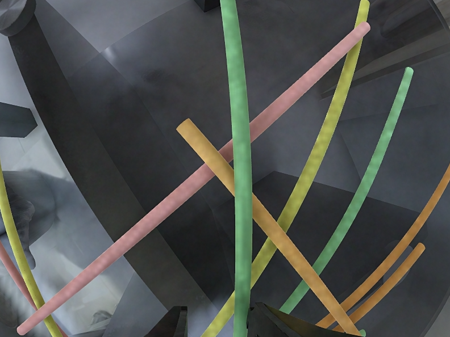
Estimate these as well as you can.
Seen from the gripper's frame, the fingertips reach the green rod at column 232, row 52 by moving 0 inches to the right, 4 inches up and 0 inches forward.
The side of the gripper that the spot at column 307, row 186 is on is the right.
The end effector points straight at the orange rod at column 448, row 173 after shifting 6 inches to the right and 2 inches up.
